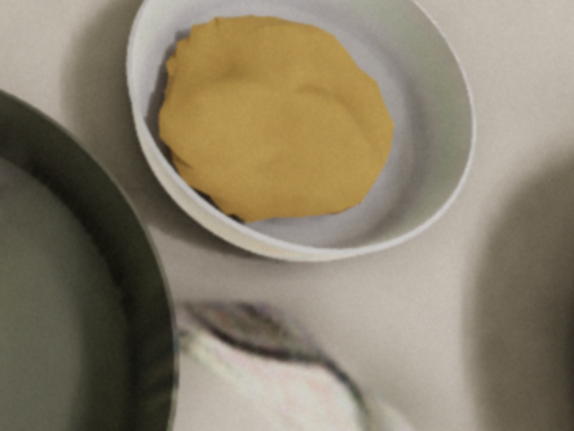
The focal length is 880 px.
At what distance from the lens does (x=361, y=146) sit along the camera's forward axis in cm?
35.9

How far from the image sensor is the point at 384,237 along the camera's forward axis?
1.150ft

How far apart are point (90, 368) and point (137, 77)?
0.115 metres

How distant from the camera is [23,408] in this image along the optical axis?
0.300m

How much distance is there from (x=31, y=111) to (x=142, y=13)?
0.221 feet

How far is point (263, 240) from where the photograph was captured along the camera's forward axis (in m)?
0.317

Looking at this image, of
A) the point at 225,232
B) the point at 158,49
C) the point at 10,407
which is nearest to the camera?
the point at 10,407

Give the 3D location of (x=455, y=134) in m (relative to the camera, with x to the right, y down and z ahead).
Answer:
(0.069, -0.034, 0.376)

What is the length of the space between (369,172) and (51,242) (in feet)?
0.424

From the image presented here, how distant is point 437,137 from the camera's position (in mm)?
384

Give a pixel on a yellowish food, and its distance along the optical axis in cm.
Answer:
[284, 103], 35.1 cm

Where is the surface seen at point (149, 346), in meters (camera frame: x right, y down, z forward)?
(-0.047, 0.045, 0.299)

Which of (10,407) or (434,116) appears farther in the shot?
(434,116)

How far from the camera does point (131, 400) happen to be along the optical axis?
305mm

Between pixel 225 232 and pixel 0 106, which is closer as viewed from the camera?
pixel 0 106

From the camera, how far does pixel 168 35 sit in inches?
14.61

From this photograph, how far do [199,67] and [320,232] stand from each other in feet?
0.274

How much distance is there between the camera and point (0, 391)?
30.0 cm
